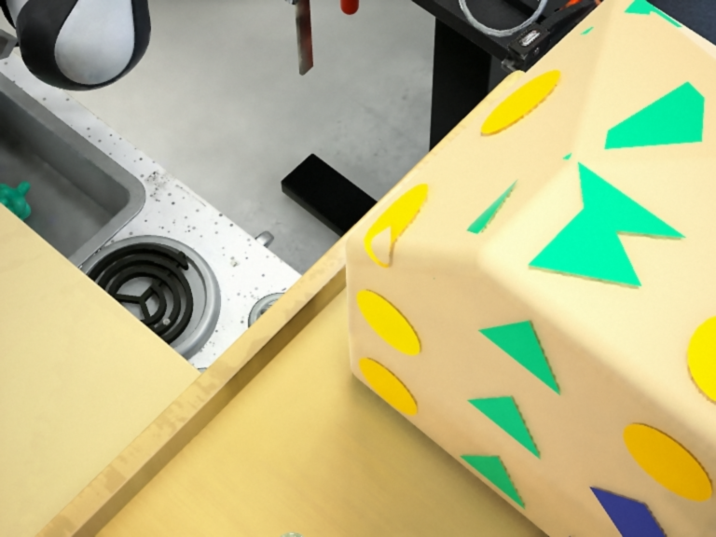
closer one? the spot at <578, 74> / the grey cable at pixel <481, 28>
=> spot at <578, 74>
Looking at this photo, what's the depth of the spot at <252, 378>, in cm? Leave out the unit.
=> 59.6
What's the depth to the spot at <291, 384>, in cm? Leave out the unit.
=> 59.4
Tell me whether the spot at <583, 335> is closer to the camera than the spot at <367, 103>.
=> Yes.
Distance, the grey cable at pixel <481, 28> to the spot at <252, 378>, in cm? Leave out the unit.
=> 53.7
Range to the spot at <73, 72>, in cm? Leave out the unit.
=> 96.4
